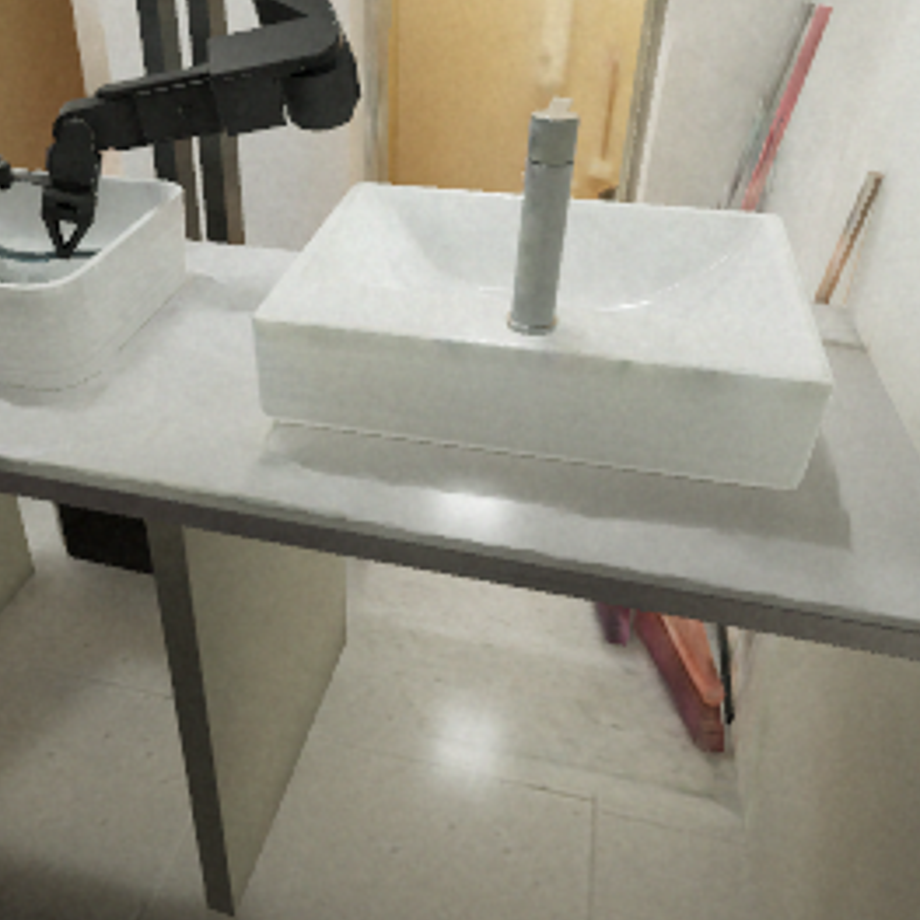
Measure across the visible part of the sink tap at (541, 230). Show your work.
Real size ≈ 16.1 cm
Edges: (531, 335), (548, 165)
Apparent size = √((548 − 531)² + (335 − 165)²) = 171 px
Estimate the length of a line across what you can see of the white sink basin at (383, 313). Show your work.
Real size ≈ 52.6 cm
Edges: (277, 286), (824, 359)
Apparent size = √((824 − 277)² + (359 − 286)²) = 552 px
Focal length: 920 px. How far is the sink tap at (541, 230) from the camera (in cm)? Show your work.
Depth = focal length × real size / apparent size = 920 × 16.1 / 171 = 86.6 cm
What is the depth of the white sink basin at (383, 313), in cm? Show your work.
Depth = focal length × real size / apparent size = 920 × 52.6 / 552 = 87.7 cm
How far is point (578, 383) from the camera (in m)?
0.854
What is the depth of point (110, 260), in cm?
110.9
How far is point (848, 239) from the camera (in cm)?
120.5
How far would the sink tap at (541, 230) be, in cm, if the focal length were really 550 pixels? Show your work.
Depth = focal length × real size / apparent size = 550 × 16.1 / 171 = 51.8 cm
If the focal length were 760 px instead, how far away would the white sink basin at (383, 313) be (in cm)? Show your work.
Depth = focal length × real size / apparent size = 760 × 52.6 / 552 = 72.4 cm
